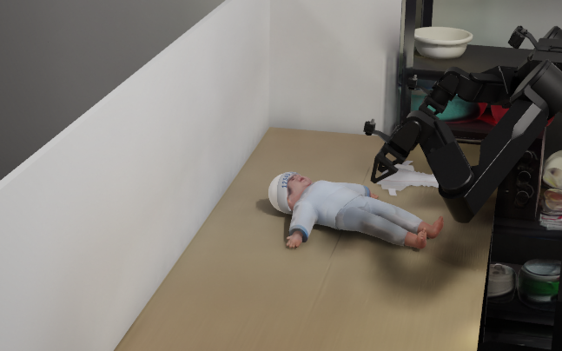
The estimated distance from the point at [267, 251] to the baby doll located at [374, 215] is 0.32 m.
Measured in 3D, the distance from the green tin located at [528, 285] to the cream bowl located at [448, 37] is 0.94 m.
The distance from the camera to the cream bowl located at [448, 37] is 4.17 m.
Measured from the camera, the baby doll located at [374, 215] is 3.17 m away.
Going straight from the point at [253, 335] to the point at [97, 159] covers 0.58 m.
